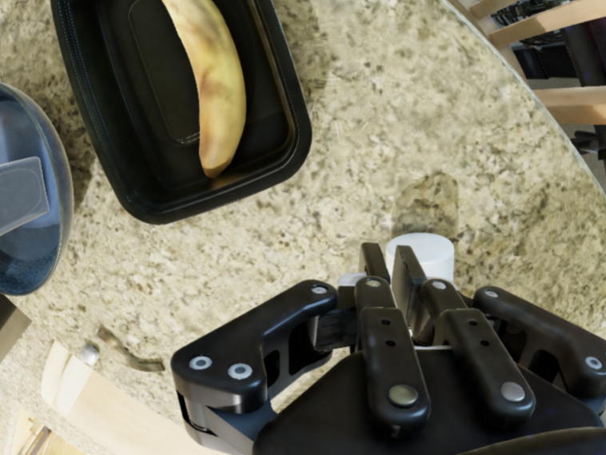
[INFO] the translucent bottle near [17, 194] depth value (cm): 24.6
[INFO] true distance point [561, 126] to the translucent bottle near [17, 194] (cm): 149.7
[INFO] farther from camera (the ripe banana near [210, 60] vs point [261, 94]): point [261, 94]
[INFO] direct distance point [352, 314]–the ripe banana near [210, 60] (cm): 18.6
[INFO] measured depth of point [528, 55] (cm): 64.7
[INFO] farther one between point [561, 126] and point [560, 190]: point [561, 126]
[INFO] range point [384, 305] to point [560, 190] (cm): 25.4
